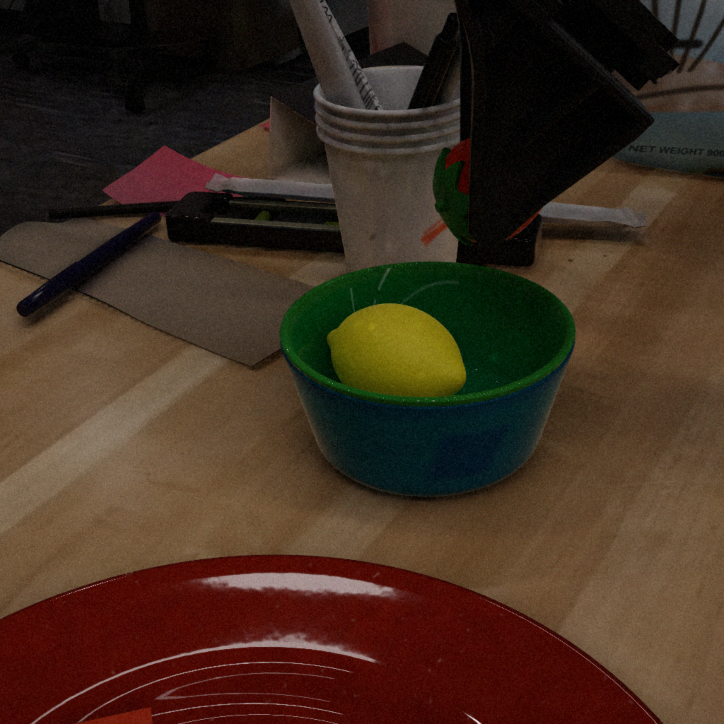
Which is farther from the spot the photo was taken from, the black utensil at pixel 429,75 or the dark pencil at pixel 107,210? Answer in JSON.

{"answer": "dark pencil"}

How far is the white straw-like stick at pixel 324,38 from me, looking through this camera in centimeters? A rough figure will do. Answer in JSON.

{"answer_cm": 52}

the depth at the spot at pixel 472,461 in centimeters? A rough figure will do. Answer in JSON.

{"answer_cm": 43}

Compute the depth difference, the spot at pixel 623,79 minus the spot at pixel 460,548. Use centimeters. A rough figure will do. Answer in JSON.

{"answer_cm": 32}

